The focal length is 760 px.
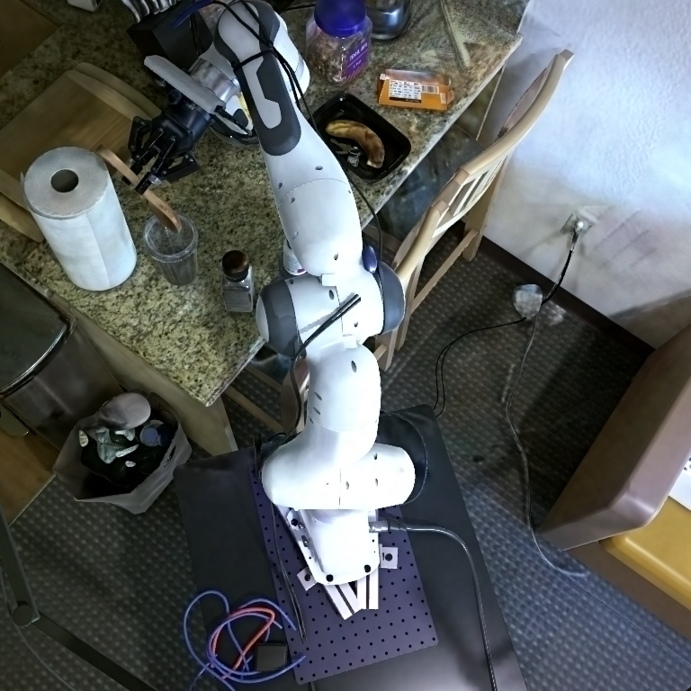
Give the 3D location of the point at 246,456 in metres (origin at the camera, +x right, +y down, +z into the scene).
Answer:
(-0.219, 0.247, 1.695)

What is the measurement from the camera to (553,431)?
2.534 meters

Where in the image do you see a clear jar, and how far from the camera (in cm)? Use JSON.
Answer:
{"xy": [341, 62], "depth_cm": 170.1}

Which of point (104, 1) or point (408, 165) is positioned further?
point (104, 1)

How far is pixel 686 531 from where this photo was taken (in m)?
1.969

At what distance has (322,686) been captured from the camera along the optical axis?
153.7 cm

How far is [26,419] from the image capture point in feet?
6.510

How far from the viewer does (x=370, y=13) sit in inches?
70.52

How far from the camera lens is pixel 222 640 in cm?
155.7

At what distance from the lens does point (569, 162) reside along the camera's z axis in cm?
213.1

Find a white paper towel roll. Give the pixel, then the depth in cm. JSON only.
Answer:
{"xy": [98, 237], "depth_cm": 139.8}

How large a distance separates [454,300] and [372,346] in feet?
1.130

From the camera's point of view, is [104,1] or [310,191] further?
[104,1]

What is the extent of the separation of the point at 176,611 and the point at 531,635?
41.82 inches

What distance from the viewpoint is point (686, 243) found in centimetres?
209.5

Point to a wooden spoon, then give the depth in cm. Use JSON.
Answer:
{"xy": [173, 223], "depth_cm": 139.5}

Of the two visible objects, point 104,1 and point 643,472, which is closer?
point 643,472

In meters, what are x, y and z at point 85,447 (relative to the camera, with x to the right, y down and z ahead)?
(-0.737, 0.289, 2.160)

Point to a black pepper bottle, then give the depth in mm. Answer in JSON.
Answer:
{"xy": [244, 297], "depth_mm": 1498}

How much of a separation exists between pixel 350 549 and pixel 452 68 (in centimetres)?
114.5

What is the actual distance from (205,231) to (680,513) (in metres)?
1.399
